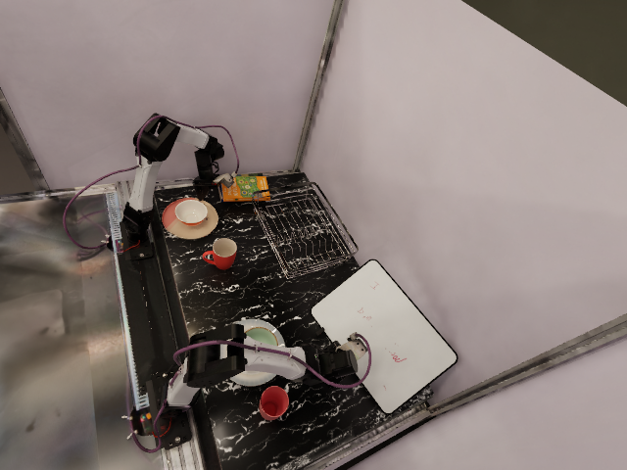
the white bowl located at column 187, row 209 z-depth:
135.1 centimeters
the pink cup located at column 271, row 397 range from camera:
99.9 centimeters
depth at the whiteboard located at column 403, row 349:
109.5 centimeters
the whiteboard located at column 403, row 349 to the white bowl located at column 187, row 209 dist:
95.7 centimeters
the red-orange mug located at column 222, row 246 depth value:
124.7 centimeters
